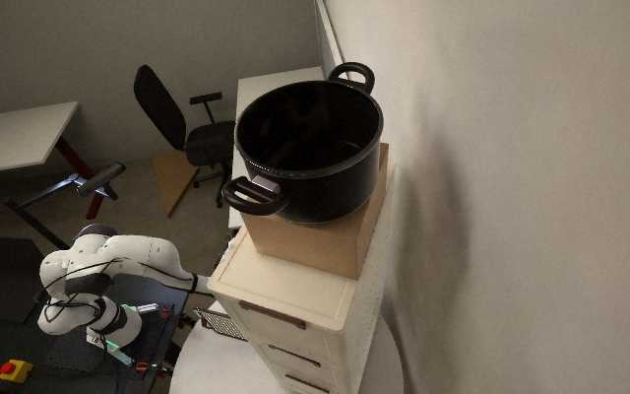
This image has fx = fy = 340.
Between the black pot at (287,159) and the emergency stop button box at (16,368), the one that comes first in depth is the black pot.
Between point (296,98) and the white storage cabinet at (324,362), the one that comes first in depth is point (296,98).
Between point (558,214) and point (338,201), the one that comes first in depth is point (558,214).
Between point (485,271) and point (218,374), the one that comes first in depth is point (485,271).
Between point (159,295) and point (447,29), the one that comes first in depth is point (447,29).
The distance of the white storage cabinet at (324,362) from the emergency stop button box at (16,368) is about 135.3 centimeters.
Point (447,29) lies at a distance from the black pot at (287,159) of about 36.6 centimeters.
